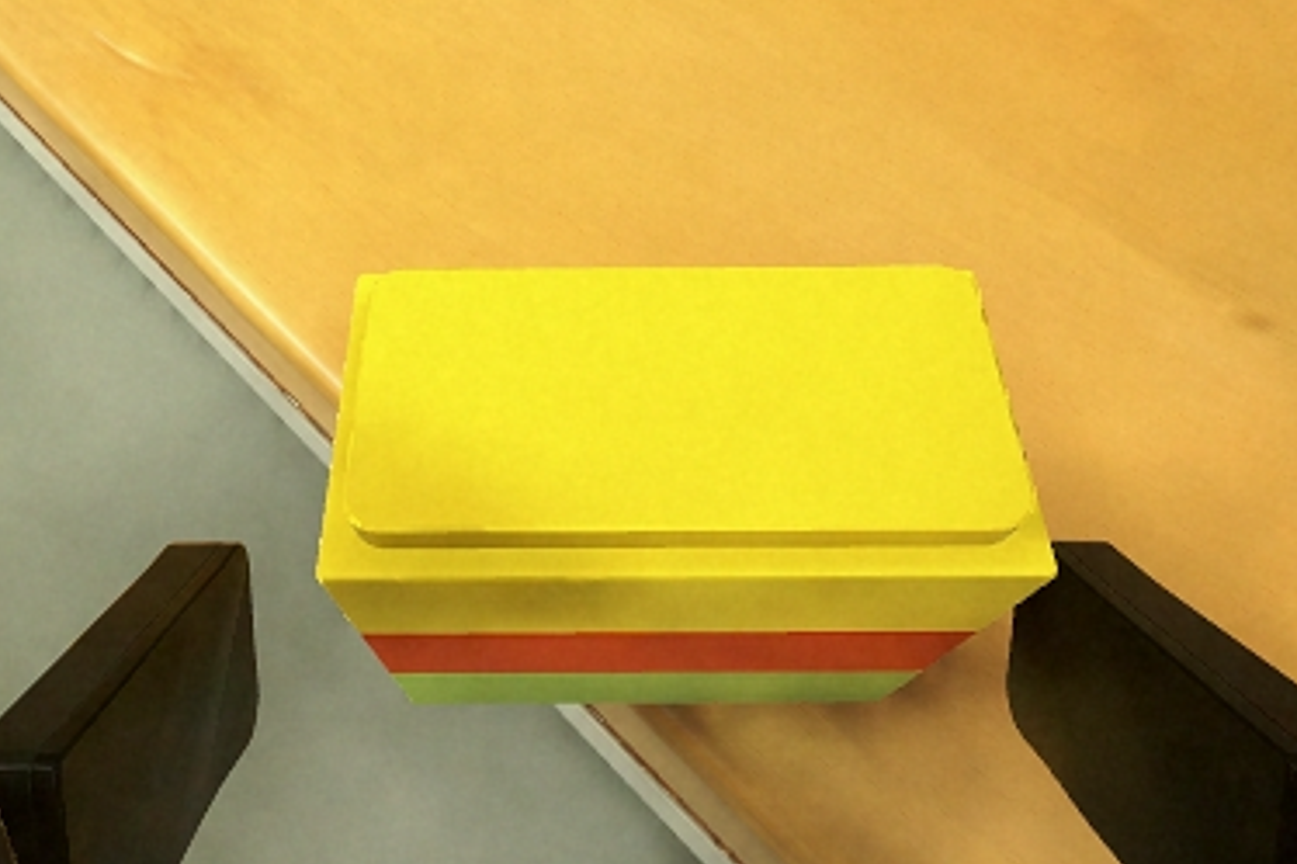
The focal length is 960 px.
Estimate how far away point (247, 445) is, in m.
0.321
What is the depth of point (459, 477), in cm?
8.2
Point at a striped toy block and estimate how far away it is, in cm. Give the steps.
Location: (553, 643)
Edge pixels: (371, 652), (950, 652)
Size in pixels = 950 - 371 = 579 px
Actual size: about 6.3 cm
Distance = focal length * actual size / size in pixels = 960 * 6.3 / 579 = 10.4 cm
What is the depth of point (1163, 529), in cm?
14.3
